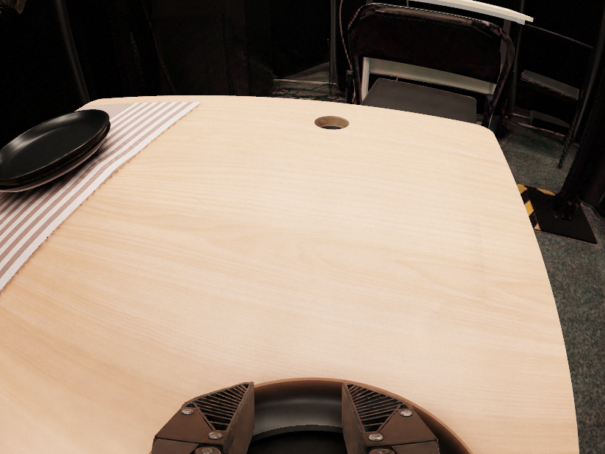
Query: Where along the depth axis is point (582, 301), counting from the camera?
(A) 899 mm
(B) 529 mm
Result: (A)
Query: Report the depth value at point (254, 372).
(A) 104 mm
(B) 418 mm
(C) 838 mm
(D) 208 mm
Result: (D)
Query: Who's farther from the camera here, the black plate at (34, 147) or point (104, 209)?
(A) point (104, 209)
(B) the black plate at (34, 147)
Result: (B)
